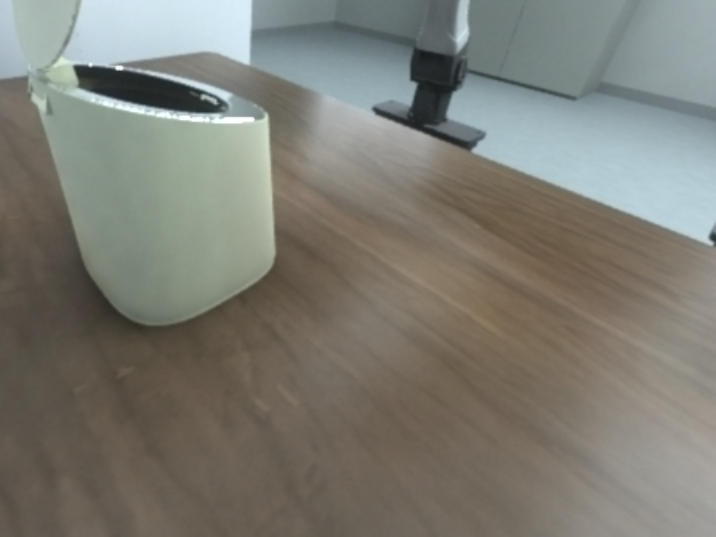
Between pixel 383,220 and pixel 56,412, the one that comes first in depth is pixel 56,412.
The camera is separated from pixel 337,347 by 284mm.
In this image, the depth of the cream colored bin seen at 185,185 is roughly 205mm.
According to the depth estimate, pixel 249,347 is 267mm from the camera.
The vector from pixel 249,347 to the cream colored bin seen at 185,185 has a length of 114mm.
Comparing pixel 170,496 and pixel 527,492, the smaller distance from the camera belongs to pixel 170,496.
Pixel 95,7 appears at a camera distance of 565mm.
